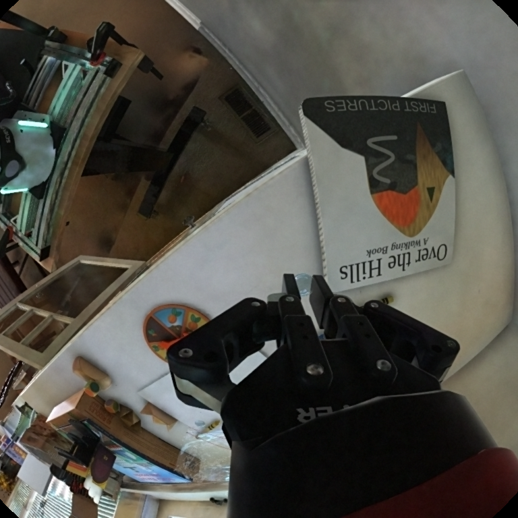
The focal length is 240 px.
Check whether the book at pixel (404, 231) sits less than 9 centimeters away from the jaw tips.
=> No
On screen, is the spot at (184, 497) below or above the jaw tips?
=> Below
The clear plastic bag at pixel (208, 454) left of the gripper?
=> Yes
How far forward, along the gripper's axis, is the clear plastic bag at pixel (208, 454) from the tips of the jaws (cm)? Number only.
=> 2.2
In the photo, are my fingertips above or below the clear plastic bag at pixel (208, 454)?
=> Above
